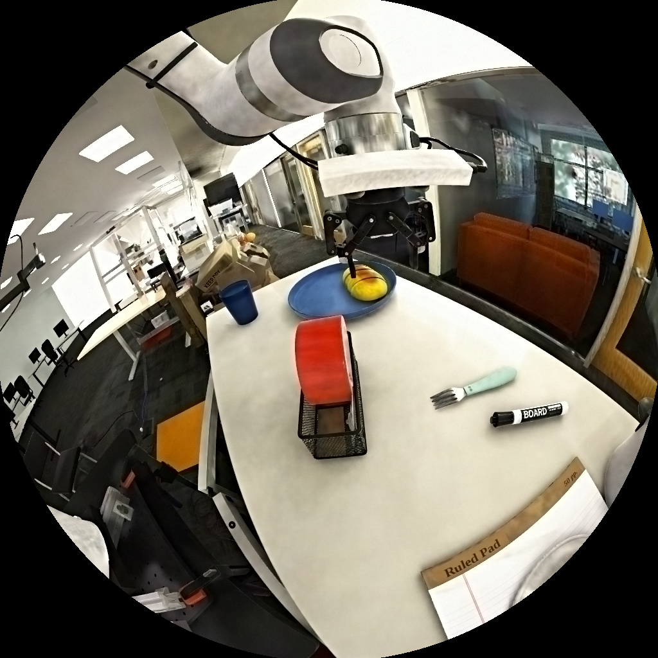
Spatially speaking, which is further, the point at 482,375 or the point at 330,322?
the point at 482,375

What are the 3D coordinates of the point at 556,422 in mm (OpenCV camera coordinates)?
(282, 116, 167)

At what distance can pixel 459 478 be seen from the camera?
174mm

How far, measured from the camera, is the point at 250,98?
4.08 inches

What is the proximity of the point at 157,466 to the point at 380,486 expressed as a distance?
445mm

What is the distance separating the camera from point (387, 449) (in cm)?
22.4

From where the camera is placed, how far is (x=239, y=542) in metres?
0.197

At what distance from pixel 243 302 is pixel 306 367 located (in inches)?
12.18

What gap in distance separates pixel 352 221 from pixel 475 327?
26.3 cm

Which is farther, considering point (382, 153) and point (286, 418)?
point (286, 418)

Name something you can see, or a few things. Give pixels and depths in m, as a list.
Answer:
- black wire mesh holder (356, 390): 0.227 m
- blue cup (244, 299): 0.465 m
- utensil (506, 375): 0.237 m
- red tape roll (332, 371): 0.217 m

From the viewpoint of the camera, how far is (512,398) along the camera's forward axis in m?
0.219

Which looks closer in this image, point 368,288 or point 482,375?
point 482,375

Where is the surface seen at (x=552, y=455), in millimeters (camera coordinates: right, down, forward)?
(255, 144, 142)

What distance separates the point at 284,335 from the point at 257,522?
0.325 metres

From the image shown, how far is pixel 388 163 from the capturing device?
14.7 centimetres

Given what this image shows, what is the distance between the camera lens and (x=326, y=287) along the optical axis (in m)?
0.543

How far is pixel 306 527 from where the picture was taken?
0.555ft
